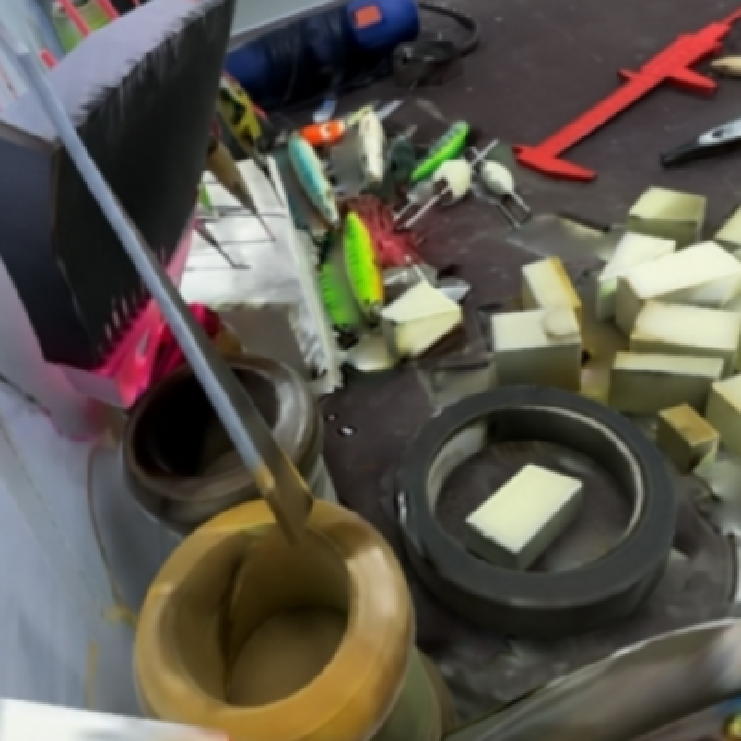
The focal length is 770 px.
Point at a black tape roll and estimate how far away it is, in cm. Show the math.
Pixel: (561, 609)
Edges: (396, 511), (676, 511)
Span in pixels = 676 - 396 = 280 px
Physical span ≈ 10.7 cm
Depth = focal length × physical span / span in pixels = 770 × 10.7 / 280 = 29.4 cm
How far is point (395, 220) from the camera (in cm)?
49.8
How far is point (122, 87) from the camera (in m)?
0.226
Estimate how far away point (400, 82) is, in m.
0.631
